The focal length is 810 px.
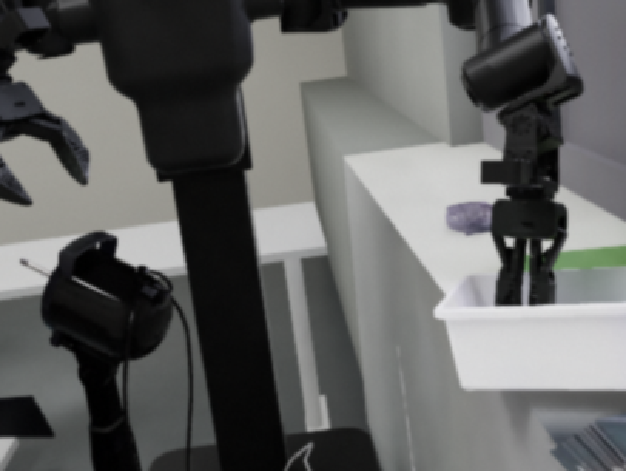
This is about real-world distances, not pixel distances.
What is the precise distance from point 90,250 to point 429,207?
38.73 inches

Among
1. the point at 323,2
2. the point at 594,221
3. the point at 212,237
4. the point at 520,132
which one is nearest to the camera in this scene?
the point at 520,132

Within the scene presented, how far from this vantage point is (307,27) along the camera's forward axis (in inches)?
54.34

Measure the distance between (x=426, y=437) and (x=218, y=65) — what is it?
825 mm

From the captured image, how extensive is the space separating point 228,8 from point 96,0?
0.22 metres

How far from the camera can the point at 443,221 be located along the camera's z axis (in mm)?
1673

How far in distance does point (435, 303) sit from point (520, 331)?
0.48 meters

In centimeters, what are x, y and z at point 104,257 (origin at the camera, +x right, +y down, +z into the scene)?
(-25.3, 2.6, 96.3)

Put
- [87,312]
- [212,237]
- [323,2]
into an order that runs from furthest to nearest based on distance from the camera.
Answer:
[212,237]
[323,2]
[87,312]

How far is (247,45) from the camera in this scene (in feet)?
4.48

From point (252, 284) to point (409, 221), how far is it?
35.5cm

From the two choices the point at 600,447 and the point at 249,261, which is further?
the point at 249,261

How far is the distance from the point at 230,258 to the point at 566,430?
0.93 m

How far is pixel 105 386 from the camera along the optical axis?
1.00 meters

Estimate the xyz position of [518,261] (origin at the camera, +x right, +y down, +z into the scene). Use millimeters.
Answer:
(255, 32, 1023)

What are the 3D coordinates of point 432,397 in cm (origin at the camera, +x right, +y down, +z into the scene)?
(21.7, 29.5, 149.2)

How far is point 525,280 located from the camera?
107.3cm

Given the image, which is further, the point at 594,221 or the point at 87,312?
the point at 594,221

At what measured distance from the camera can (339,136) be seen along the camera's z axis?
2.92 metres

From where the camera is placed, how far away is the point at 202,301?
1.69 m

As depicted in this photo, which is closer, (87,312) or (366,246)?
(87,312)

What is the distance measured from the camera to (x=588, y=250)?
49.79 inches

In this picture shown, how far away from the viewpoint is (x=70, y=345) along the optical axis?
98.1cm
